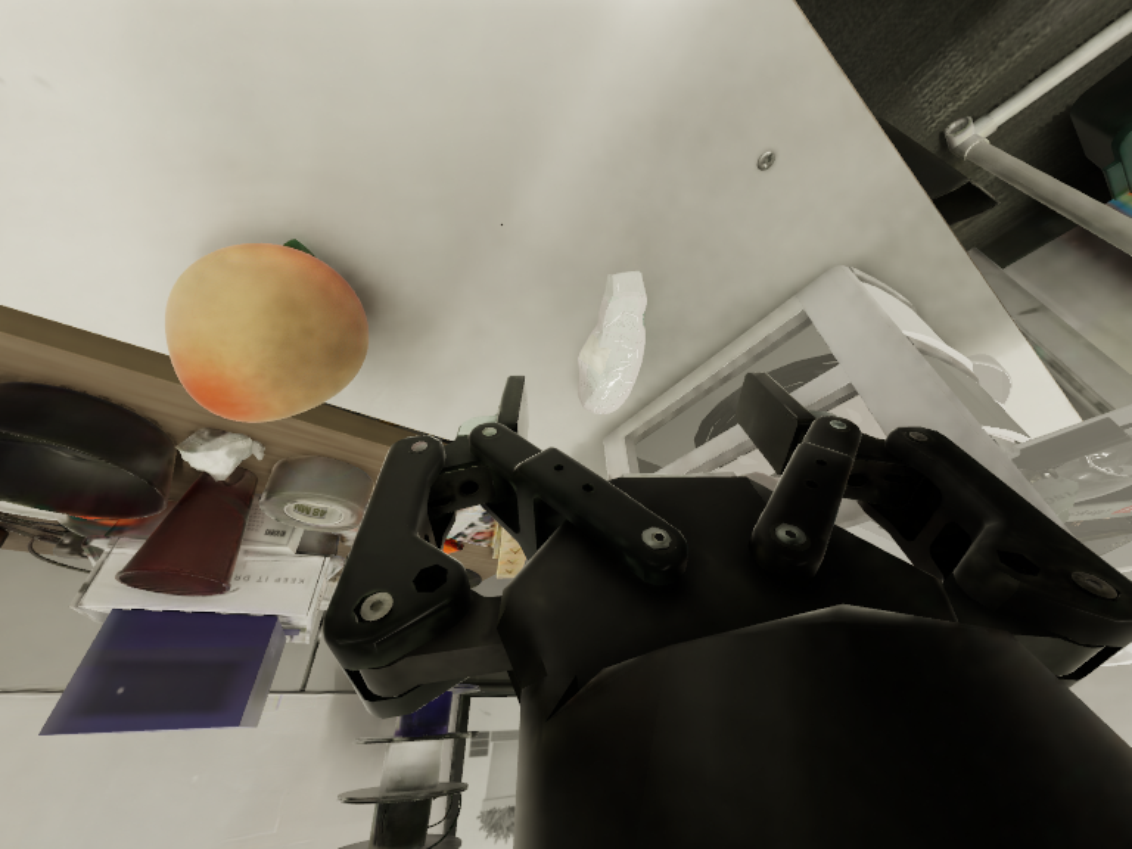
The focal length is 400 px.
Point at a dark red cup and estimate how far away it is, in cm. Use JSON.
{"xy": [195, 540], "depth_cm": 40.6}
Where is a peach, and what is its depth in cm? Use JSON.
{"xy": [255, 350], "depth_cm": 15.3}
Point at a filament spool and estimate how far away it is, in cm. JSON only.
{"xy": [425, 718], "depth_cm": 67.7}
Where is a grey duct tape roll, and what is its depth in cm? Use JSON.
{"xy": [342, 507], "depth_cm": 47.2}
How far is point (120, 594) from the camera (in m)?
0.430
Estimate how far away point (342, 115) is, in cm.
14.9
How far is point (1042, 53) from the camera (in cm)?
75.2
